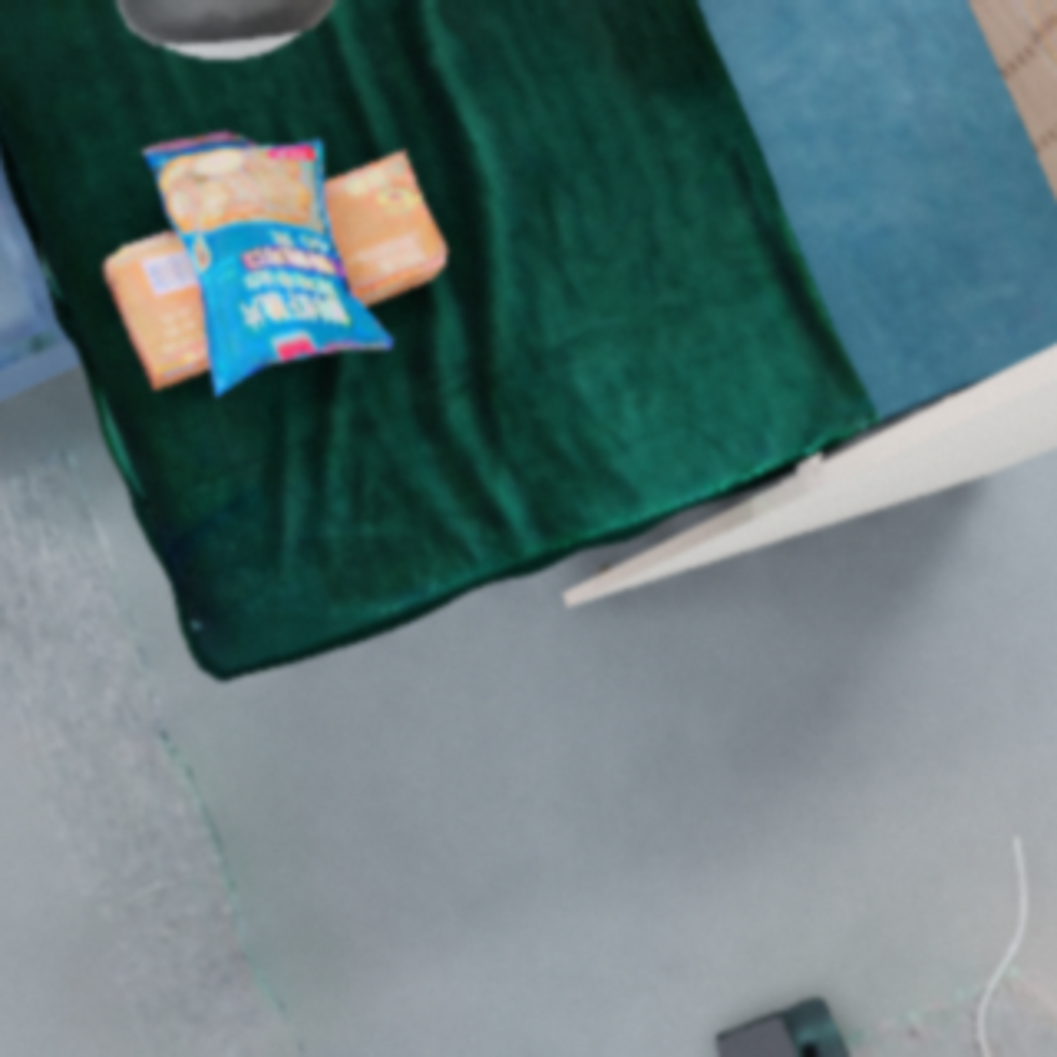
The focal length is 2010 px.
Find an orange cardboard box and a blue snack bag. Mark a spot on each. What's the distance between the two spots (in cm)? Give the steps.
Orange cardboard box: pixel (381, 193), depth ≈ 139.8 cm
Blue snack bag: pixel (279, 229), depth ≈ 134.4 cm
Difference across the image ≈ 7.6 cm
Depth difference = 139.8 − 134.4 = 5.4 cm
Straight-line distance = √(difference across the image² + depth difference²) = √(7.6² + 5.4²) = 9.3 cm
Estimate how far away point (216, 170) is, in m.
1.350
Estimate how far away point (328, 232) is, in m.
1.368
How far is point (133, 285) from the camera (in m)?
1.371
